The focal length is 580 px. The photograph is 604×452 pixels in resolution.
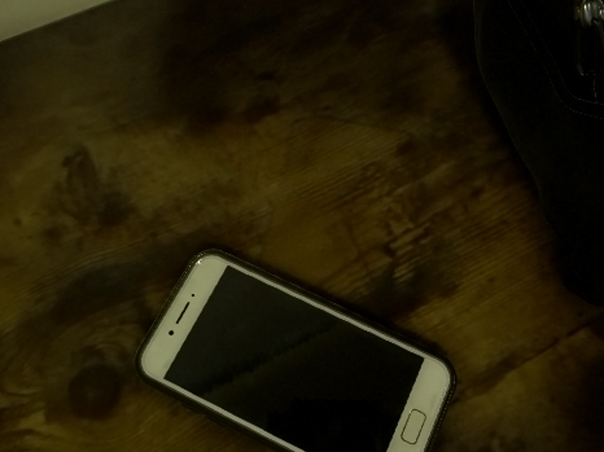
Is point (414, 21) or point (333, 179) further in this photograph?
point (414, 21)

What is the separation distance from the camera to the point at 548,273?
0.287m

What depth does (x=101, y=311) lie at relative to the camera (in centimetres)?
29.4

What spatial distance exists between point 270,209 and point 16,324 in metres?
0.136

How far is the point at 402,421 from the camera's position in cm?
25.9

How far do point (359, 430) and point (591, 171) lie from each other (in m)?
0.148

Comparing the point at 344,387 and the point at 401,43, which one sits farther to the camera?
the point at 401,43

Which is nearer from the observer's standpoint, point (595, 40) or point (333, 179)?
point (595, 40)

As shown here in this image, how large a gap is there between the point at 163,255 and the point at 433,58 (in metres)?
0.190

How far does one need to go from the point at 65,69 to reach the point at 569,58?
277 mm

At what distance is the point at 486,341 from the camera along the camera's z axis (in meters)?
0.277

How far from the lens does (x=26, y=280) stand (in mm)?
302

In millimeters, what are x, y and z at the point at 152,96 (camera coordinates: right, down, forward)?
(-85, -75, 337)

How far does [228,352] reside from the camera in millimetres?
275

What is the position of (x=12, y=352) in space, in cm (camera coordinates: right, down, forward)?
(-13.8, 6.1, 29.0)

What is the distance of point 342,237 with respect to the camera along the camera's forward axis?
0.300 metres

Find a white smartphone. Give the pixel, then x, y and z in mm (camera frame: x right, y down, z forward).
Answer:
(345, 431), at (20, 92, 259)

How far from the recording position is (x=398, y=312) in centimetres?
28.5
